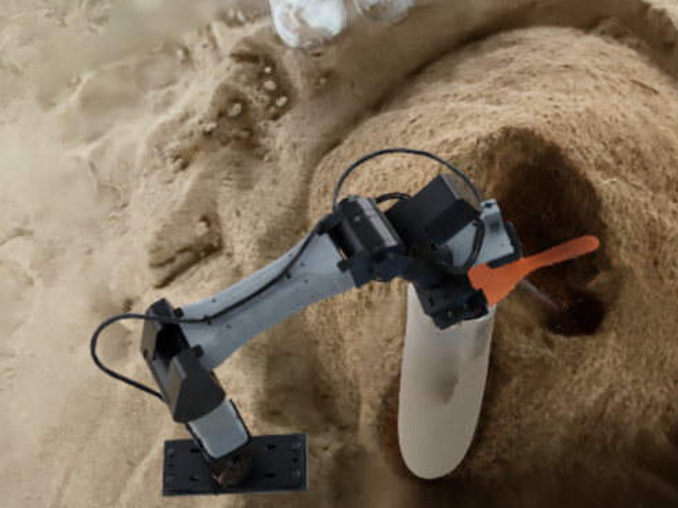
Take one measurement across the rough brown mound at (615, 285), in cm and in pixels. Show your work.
Physical size ≈ 8.7 cm
Edge pixels: (582, 296), (643, 277)
Size in pixels = sqrt((643 - 582)^2 + (296 - 277)^2) = 64 px
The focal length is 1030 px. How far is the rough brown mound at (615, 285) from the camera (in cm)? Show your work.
Distance from the camera = focal length * physical size / size in pixels = 1030 * 8.7 / 64 = 140.0 cm
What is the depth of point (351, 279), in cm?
106.7
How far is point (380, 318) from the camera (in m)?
1.539
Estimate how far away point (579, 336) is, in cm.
144.8
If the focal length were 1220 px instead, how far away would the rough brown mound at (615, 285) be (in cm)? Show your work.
Distance from the camera = focal length * physical size / size in pixels = 1220 * 8.7 / 64 = 165.8 cm
